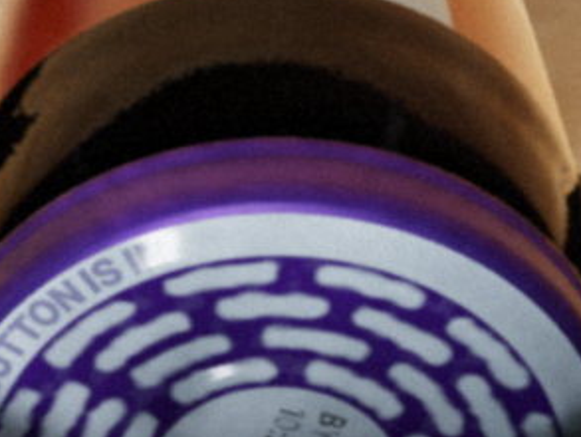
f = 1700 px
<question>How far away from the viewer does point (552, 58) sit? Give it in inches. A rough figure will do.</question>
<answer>15 inches.</answer>
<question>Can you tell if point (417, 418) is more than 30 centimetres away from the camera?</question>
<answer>No.</answer>
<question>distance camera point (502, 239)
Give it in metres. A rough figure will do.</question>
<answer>0.15 metres.</answer>
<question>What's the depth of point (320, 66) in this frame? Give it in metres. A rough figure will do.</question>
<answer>0.16 metres.</answer>
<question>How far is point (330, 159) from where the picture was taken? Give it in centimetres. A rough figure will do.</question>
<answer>15 centimetres.</answer>
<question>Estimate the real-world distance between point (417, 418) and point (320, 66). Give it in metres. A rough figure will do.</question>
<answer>0.03 metres.</answer>
